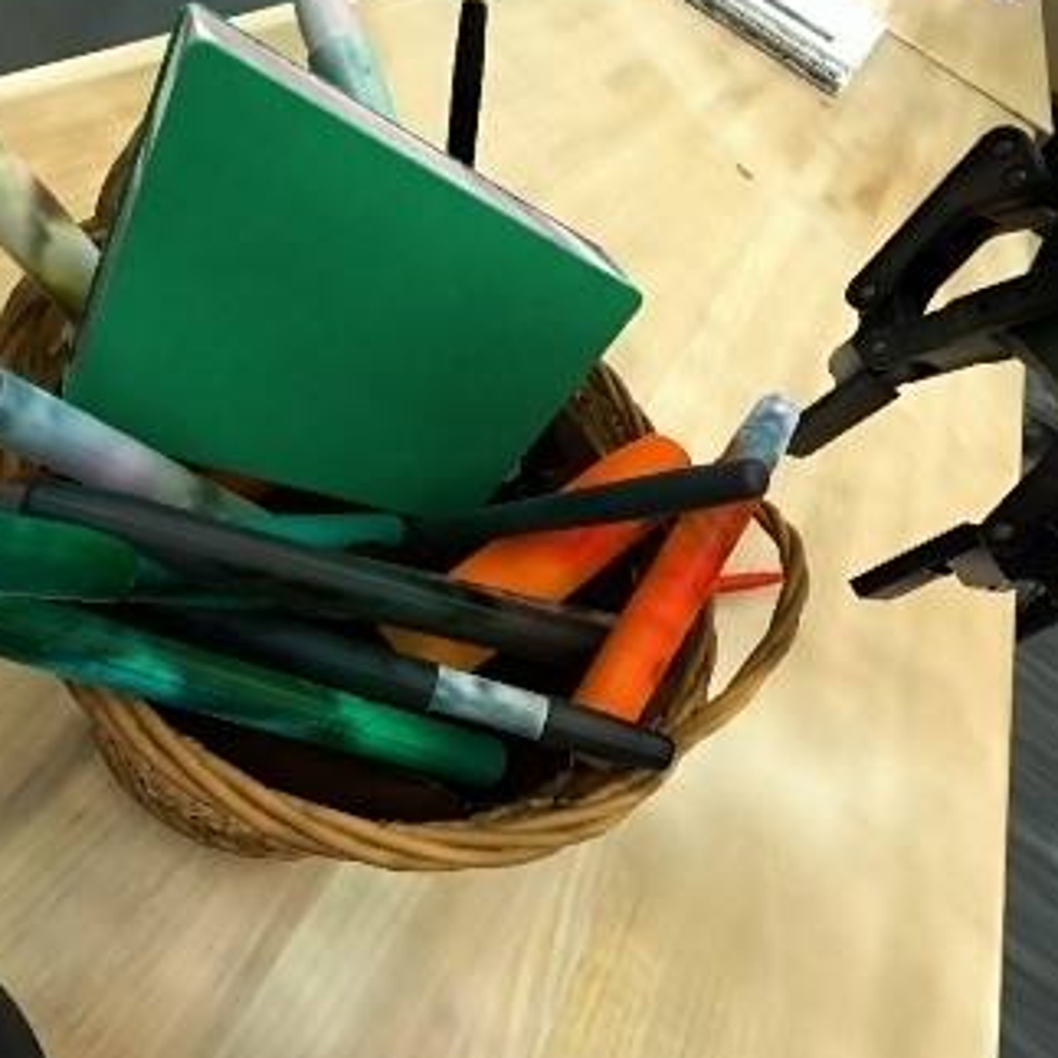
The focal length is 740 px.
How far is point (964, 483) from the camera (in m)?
0.47
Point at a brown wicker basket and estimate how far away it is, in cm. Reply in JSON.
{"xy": [486, 836], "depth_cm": 12.6}
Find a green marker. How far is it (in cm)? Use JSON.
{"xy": [145, 660], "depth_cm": 11.9}
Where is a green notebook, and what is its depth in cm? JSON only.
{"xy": [296, 240], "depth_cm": 13.1}
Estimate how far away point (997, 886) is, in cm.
30.8
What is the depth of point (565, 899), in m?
0.24
